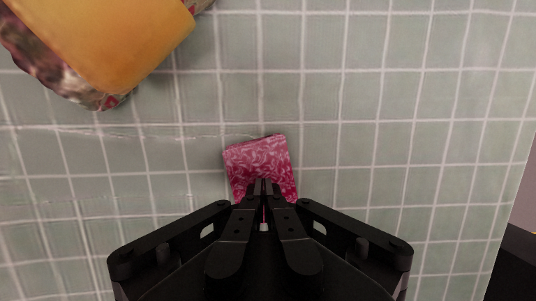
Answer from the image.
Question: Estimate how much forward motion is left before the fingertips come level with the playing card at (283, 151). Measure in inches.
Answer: 0.8 inches

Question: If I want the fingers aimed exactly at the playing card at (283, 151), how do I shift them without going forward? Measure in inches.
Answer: 0.8 inches right, 1.3 inches up

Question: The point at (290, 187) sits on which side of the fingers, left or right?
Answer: Right

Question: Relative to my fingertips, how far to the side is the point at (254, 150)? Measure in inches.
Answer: 0.3 inches left

